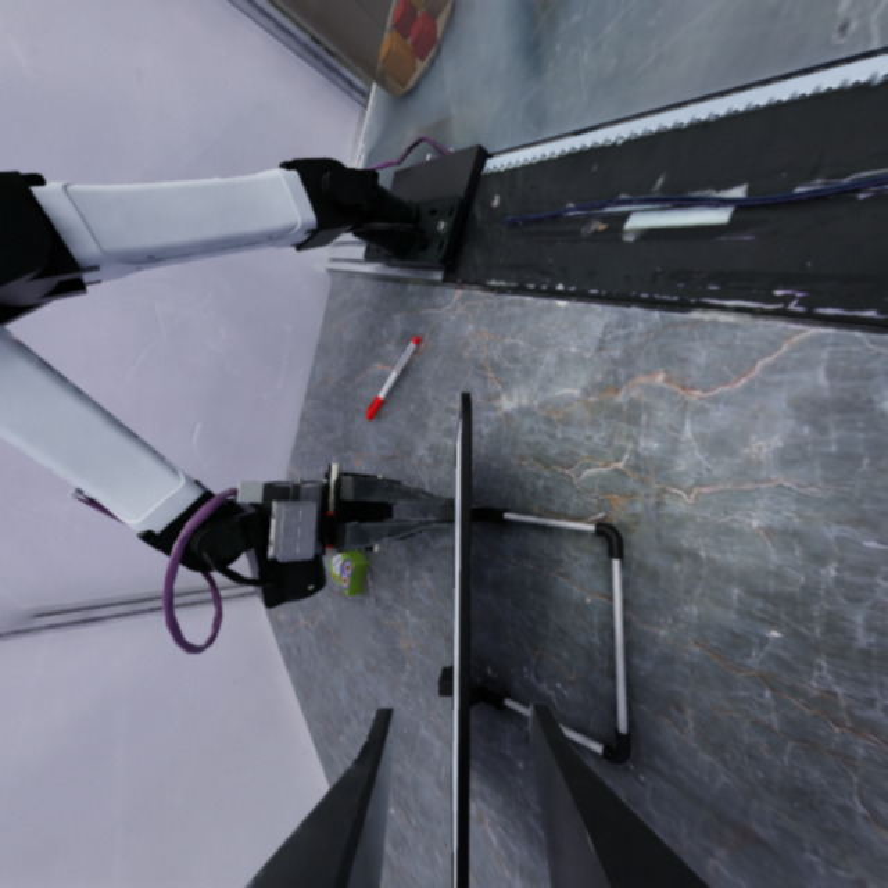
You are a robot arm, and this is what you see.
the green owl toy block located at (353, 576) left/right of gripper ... Left
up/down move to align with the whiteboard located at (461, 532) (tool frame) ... Up by 8.0 cm
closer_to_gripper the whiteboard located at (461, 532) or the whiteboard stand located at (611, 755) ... The whiteboard
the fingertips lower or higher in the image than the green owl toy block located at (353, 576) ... Lower
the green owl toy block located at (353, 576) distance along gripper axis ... 37.0 cm
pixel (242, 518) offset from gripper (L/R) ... Left by 18.9 cm
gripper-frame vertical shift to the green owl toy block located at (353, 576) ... Down by 2.9 cm
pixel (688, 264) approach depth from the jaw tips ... 8.6 cm
